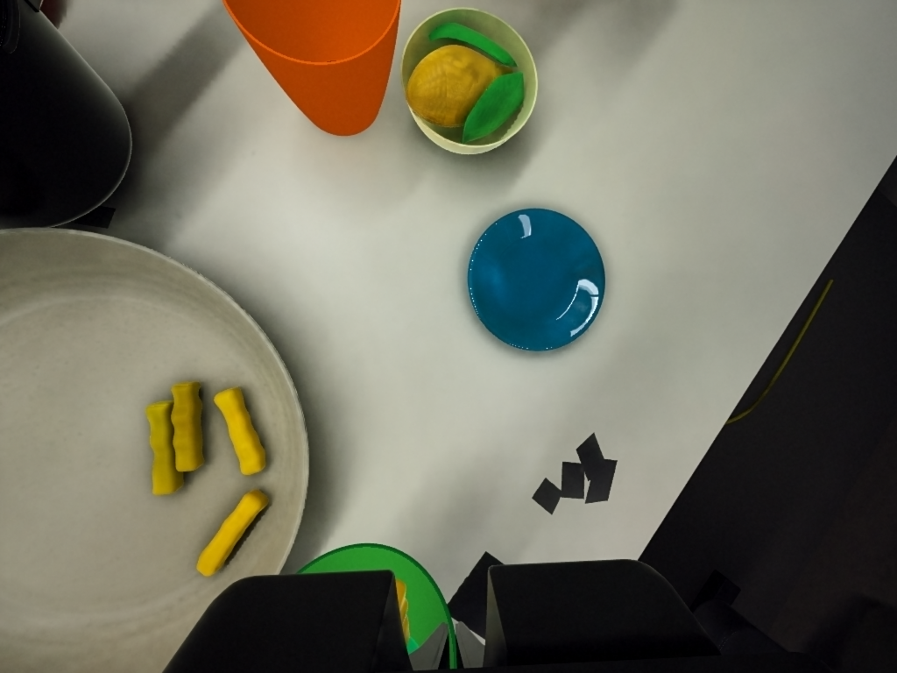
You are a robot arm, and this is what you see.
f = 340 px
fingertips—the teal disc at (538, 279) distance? The Euclidean distance from the gripper fingertips to the teal disc at (538, 279) is 202 mm.
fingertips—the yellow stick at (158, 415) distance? The Euclidean distance from the gripper fingertips to the yellow stick at (158, 415) is 193 mm.
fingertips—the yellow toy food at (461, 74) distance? The Euclidean distance from the gripper fingertips to the yellow toy food at (461, 74) is 252 mm.
